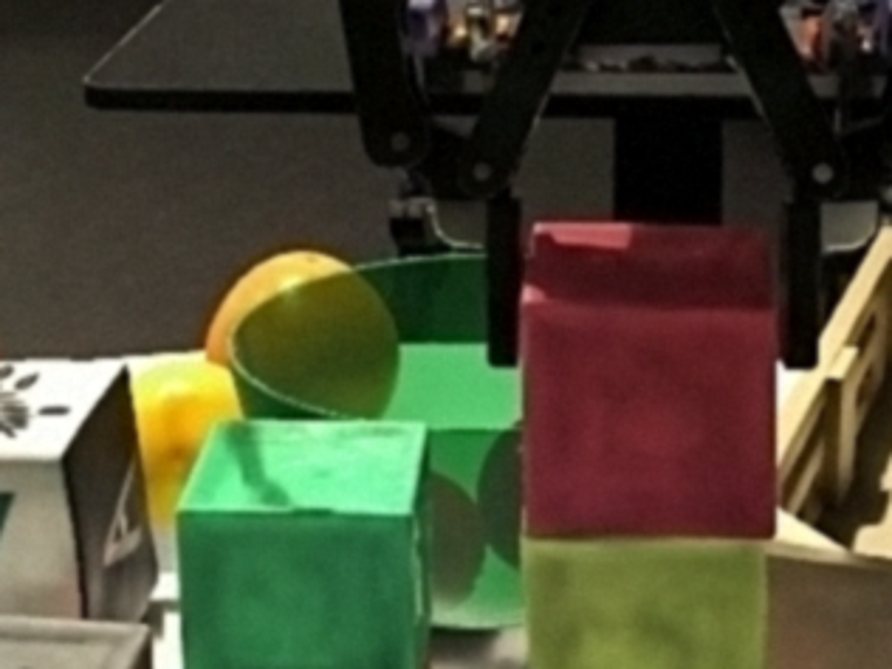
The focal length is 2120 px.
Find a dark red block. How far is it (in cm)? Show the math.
Pixel: (673, 458)
Opposite edges: (522, 379), (775, 382)
Size in the image = √((775 − 522)² + (382 − 379)²) = 253 px
Actual size ≈ 5.3 cm
Depth = focal length × actual size / size in the image = 2120 × 5.3 / 253 = 44.4 cm
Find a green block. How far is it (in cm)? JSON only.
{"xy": [263, 574], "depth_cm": 48.4}
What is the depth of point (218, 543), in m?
0.48
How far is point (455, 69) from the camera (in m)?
1.12
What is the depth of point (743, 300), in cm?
45.4
